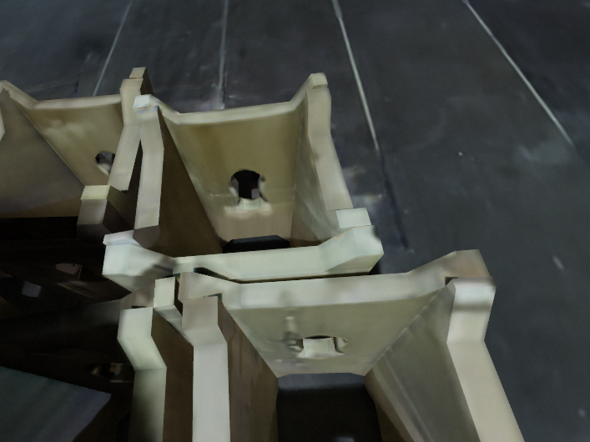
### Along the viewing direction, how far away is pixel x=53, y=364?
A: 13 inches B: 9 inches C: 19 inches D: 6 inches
D

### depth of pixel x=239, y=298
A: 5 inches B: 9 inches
A

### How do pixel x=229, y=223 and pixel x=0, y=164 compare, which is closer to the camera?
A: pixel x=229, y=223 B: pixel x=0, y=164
B

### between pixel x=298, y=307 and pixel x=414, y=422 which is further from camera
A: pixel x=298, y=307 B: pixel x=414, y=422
B

